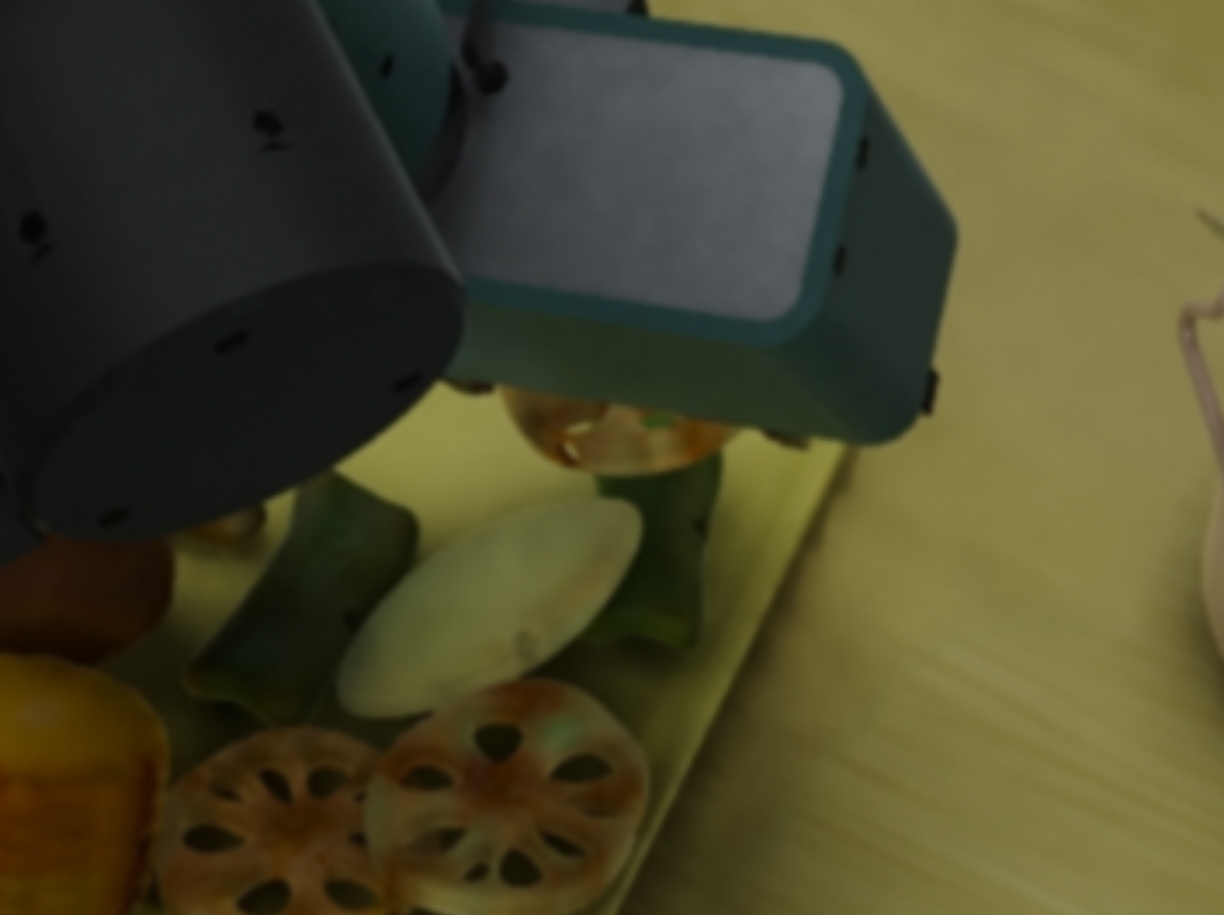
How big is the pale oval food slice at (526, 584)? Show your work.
Real size ≈ 6.8 cm
Edges: (340, 703), (638, 513)
Size in the image = √((638 - 340)² + (703 - 513)²) = 353 px
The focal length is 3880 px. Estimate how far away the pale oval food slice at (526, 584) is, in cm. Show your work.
Depth = focal length × real size / size in the image = 3880 × 6.8 / 353 = 74.7 cm
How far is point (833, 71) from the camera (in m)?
0.555
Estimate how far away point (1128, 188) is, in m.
0.826
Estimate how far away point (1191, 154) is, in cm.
83.2
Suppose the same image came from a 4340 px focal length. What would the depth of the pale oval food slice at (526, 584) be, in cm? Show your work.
Depth = focal length × real size / size in the image = 4340 × 6.8 / 353 = 83.6 cm
